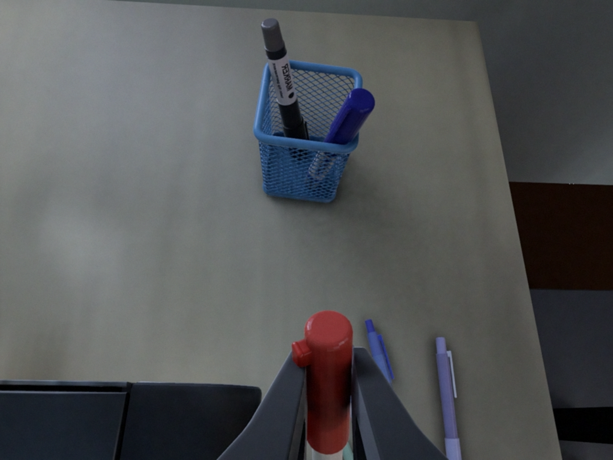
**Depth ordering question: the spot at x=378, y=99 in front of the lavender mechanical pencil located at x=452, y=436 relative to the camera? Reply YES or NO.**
NO

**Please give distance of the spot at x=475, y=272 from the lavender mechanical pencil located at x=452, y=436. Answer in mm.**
140 mm

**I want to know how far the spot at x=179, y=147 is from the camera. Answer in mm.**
437 mm

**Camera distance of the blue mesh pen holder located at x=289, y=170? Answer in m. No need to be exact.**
0.43 m

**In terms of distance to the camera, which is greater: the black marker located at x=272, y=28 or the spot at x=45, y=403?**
the black marker located at x=272, y=28

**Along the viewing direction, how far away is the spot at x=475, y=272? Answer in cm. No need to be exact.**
41 cm

